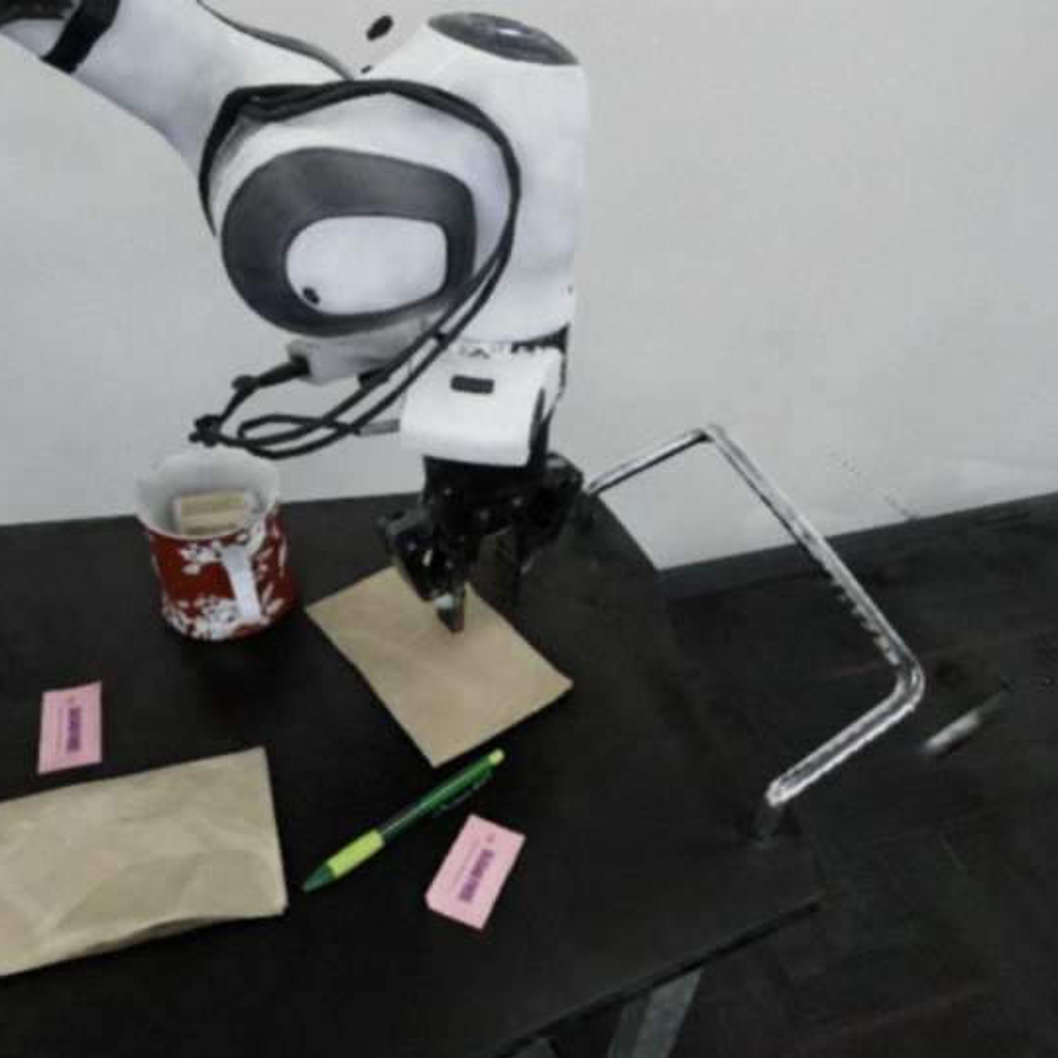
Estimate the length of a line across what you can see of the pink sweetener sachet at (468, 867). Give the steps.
Real size ≈ 3.5 cm
Edges: (446, 857), (503, 884)
Size in the image = √((503 - 446)² + (884 - 857)²) = 63 px
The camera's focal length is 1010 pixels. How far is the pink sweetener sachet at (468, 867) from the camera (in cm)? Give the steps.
Distance = focal length × real size / size in the image = 1010 × 3.5 / 63 = 56.1 cm
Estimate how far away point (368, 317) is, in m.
0.451
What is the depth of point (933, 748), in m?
1.845
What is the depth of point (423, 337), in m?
0.428
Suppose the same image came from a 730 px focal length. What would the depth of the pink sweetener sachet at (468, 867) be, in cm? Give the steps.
Distance = focal length × real size / size in the image = 730 × 3.5 / 63 = 40.6 cm
